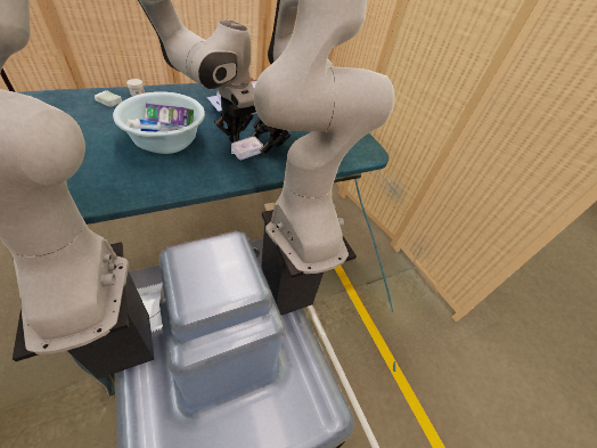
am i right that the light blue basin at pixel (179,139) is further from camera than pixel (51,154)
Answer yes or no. Yes
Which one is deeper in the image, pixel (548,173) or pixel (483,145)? pixel (483,145)
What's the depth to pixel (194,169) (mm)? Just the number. 886
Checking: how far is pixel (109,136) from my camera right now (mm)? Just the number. 938
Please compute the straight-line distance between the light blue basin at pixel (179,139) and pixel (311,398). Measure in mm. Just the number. 829
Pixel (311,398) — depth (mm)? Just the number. 863
